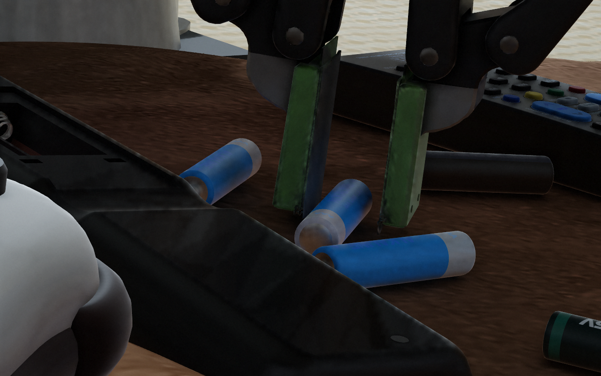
Operator: From where this photo was taken, how far away is the blue battery near (x=414, y=257)? Use m.
Robot: 0.53
Operator: Which is nearest the camera out of the surface at (x=404, y=99) and the surface at (x=596, y=52)?
Robot: surface at (x=404, y=99)
Operator: Find out if the surface at (x=21, y=209) is farther than 0.13 m from the camera
Yes or no?
Robot: yes
Operator: Which of these two is further from the camera: the surface at (x=235, y=62), the surface at (x=527, y=118)?
Robot: surface at (x=235, y=62)
Operator: The blue battery near (x=414, y=257) is how far from the surface at (x=404, y=99)? Use m.
Robot: 0.05
